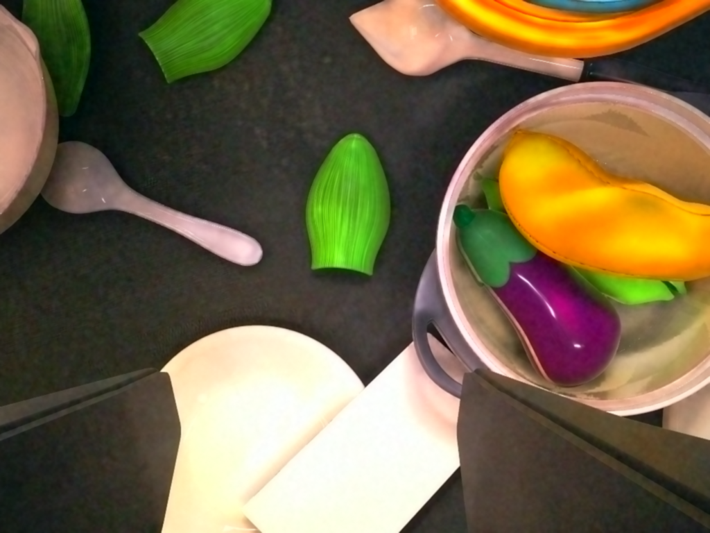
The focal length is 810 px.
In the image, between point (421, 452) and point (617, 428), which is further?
point (421, 452)

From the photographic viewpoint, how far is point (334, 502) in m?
0.317

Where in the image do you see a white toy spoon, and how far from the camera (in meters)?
[78, 192], 0.332 meters

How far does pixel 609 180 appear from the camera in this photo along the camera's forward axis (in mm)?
272

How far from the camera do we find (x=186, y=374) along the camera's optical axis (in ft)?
1.071

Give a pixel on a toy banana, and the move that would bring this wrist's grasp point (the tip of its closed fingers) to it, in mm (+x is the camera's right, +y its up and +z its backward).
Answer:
(598, 217), offset (85, 32, -168)

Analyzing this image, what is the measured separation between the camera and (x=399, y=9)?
1.085 feet

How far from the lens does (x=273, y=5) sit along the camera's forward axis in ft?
1.136

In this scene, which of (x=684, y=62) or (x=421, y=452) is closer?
(x=421, y=452)

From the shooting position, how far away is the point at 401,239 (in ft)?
1.107

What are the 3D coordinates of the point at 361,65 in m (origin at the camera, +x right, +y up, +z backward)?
(0.003, 0.085, -0.343)

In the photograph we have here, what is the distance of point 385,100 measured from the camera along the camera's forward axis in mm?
342

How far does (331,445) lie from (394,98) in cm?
14.5

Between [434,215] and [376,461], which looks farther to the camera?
[434,215]

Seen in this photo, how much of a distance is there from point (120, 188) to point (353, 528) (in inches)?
6.60

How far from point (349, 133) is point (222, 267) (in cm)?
7.8

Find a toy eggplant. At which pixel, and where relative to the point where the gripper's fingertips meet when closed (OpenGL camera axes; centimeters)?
(527,292), offset (6.7, 0.7, -19.5)

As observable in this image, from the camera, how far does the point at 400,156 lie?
34.0 cm

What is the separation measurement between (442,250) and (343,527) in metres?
0.119

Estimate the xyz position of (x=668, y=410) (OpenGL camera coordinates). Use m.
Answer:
(0.125, -0.057, -0.323)
